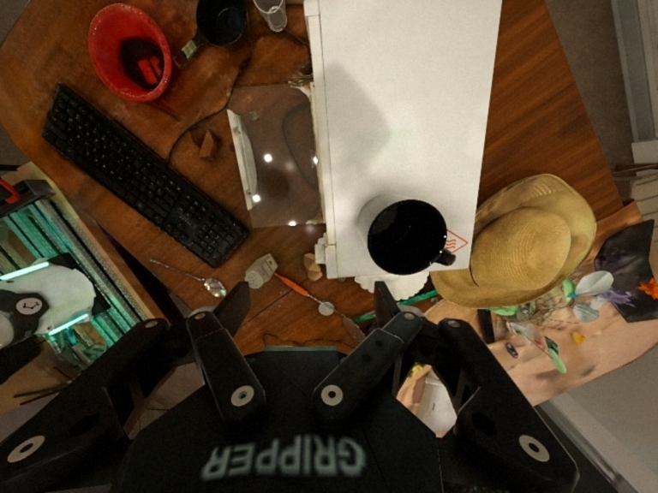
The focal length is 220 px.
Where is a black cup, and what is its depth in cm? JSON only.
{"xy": [407, 224], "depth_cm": 31.4}
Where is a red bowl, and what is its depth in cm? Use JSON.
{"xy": [139, 63], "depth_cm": 43.8}
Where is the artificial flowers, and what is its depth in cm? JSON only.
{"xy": [598, 286], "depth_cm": 43.3}
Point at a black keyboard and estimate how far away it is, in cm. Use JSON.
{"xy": [200, 218], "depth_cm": 50.8}
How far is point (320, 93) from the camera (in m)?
0.271
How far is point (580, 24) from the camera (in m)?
1.020
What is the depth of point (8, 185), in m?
0.494
